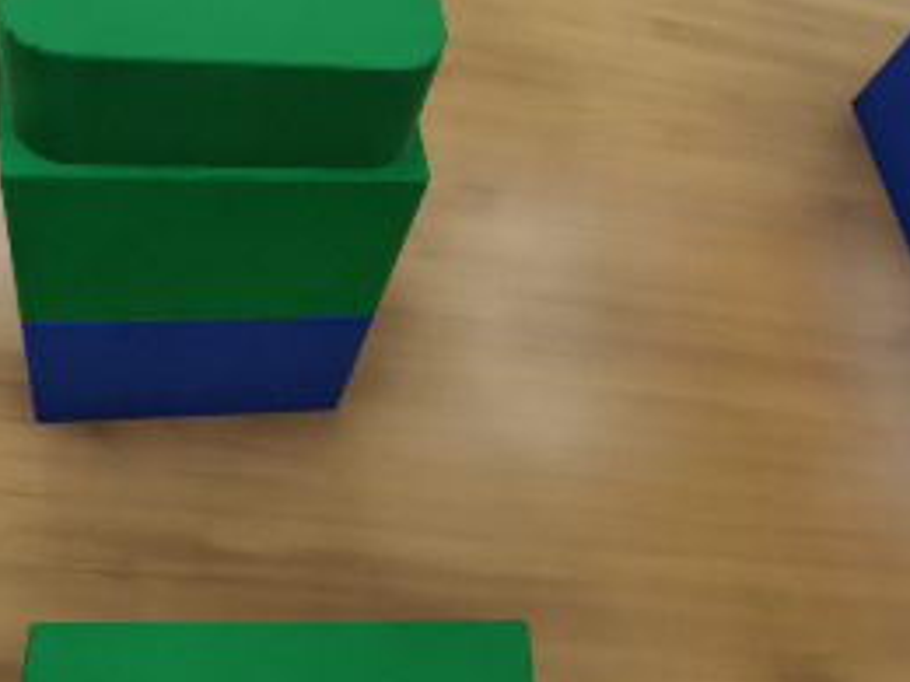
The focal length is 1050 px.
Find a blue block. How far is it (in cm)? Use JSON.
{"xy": [204, 375], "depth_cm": 20.6}
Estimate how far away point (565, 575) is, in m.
0.225
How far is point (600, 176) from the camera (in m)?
0.272
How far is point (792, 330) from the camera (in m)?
0.265
